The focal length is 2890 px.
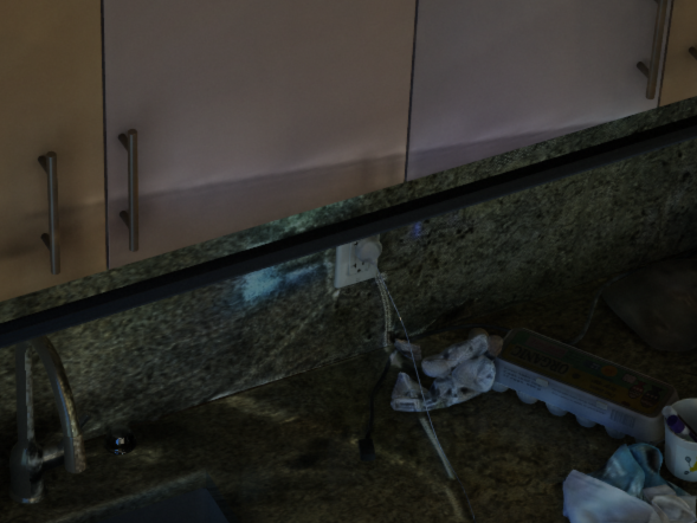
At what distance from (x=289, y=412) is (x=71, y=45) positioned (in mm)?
1060

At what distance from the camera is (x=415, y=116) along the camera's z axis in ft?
11.933

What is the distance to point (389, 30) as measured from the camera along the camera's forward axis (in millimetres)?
3525

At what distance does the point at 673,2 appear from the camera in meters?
3.732

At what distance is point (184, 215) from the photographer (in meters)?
3.553

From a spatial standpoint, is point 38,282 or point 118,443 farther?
point 118,443

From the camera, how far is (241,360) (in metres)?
4.218

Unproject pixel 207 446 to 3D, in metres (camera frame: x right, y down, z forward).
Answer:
(-0.203, 0.267, 4.167)

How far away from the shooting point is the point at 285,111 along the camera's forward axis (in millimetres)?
3526

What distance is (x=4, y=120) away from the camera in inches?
130.91

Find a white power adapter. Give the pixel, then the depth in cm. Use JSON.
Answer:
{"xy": [366, 249], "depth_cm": 415.1}

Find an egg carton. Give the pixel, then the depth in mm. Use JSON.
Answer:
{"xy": [575, 372], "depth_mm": 4217}

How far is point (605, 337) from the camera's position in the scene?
4377mm

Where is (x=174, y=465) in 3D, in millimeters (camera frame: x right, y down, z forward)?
(-249, 292, 4135)

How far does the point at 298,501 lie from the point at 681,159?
0.819 metres

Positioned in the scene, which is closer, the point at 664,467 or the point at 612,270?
the point at 664,467

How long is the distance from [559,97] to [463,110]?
145mm

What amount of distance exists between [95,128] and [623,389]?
43.68 inches

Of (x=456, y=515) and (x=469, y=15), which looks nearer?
(x=469, y=15)
